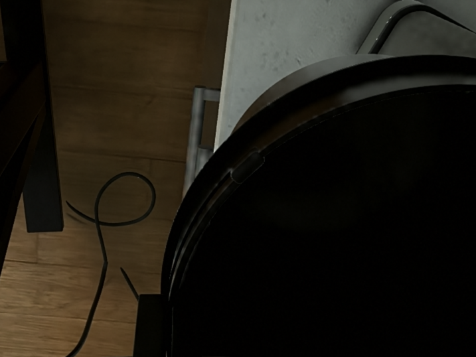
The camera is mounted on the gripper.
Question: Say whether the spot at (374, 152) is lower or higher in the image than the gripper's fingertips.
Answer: higher

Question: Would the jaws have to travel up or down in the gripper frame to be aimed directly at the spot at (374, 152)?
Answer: up

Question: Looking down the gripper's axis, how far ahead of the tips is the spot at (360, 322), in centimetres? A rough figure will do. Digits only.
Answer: 9

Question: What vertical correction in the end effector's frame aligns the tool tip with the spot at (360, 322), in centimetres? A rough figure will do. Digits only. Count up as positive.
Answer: -5

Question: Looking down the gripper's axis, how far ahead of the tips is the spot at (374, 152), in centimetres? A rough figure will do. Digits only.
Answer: 9

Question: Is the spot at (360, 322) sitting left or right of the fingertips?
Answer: right

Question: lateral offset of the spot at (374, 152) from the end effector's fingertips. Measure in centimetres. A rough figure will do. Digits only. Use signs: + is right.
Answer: +7

